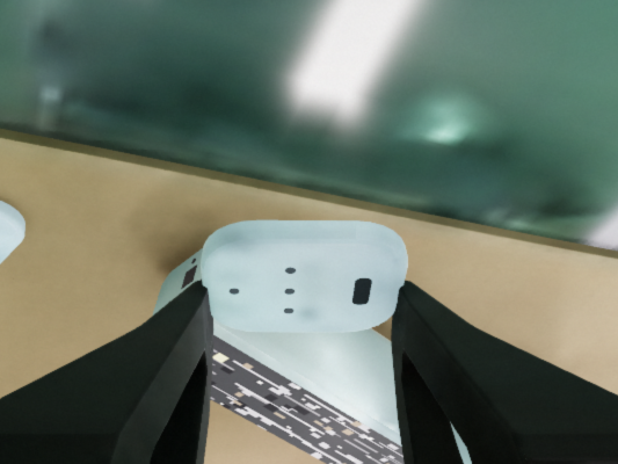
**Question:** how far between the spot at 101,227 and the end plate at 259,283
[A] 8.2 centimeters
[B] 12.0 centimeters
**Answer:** A

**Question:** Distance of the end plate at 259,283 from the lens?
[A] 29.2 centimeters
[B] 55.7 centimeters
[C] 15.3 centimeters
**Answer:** C

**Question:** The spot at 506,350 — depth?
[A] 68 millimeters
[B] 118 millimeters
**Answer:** B

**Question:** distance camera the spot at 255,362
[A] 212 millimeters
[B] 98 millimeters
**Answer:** A

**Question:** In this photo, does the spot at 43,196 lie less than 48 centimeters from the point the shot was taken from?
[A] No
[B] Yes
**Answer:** B

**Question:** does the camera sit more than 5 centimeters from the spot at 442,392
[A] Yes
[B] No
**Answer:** A

